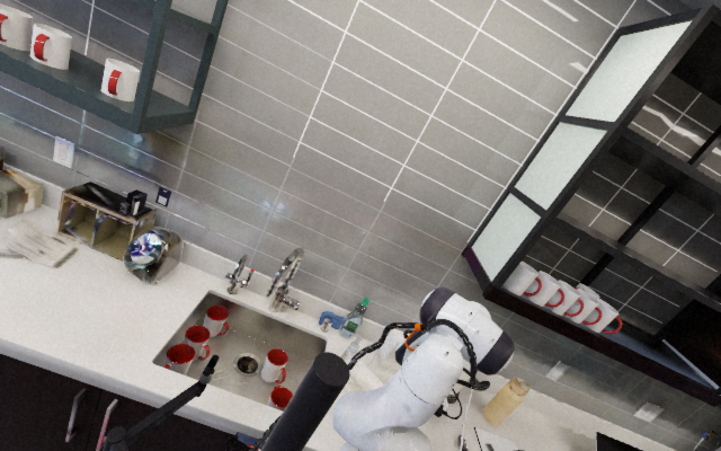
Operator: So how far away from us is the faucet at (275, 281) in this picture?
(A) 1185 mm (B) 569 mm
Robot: (A) 1185 mm
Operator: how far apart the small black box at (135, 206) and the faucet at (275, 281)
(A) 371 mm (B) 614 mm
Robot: (B) 614 mm
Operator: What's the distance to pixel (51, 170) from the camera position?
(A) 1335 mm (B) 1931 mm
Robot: (A) 1335 mm
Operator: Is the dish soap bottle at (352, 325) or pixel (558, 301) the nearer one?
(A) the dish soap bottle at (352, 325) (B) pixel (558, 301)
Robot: (B) pixel (558, 301)
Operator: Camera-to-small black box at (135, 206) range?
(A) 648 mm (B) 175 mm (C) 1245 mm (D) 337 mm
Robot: (C) 1245 mm
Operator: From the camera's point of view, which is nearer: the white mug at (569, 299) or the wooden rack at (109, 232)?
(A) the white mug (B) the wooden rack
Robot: (A) the white mug
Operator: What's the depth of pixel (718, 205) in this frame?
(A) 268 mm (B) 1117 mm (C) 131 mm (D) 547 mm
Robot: (B) 1117 mm
